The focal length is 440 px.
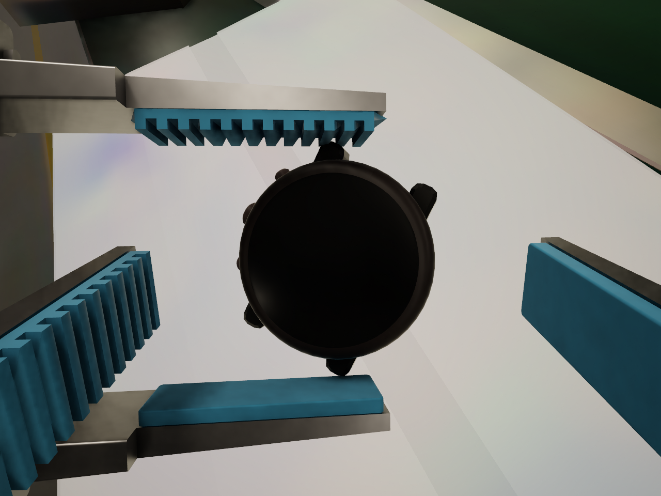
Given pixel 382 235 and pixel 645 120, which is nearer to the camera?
pixel 382 235

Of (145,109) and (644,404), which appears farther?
(145,109)

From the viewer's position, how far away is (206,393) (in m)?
0.09

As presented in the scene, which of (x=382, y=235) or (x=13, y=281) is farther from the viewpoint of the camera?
(x=13, y=281)

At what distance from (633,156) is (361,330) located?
223 mm

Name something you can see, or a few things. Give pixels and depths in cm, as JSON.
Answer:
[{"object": "black watch case", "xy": [352, 296], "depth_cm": 9.5}]

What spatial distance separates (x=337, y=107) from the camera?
87 mm

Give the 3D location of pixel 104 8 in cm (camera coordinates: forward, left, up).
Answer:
(55.5, 28.4, 30.1)

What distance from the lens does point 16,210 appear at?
151.5 centimetres

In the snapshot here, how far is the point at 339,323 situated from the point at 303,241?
0.064ft

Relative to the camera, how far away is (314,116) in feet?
0.28

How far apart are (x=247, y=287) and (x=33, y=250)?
5.074 ft

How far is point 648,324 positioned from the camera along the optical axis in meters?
0.06

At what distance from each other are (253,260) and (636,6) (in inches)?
14.73

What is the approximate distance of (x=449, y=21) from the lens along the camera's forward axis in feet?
1.18

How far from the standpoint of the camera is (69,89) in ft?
0.25

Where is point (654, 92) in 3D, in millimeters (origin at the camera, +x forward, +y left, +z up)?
(269, -197, 95)

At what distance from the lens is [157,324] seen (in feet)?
0.29
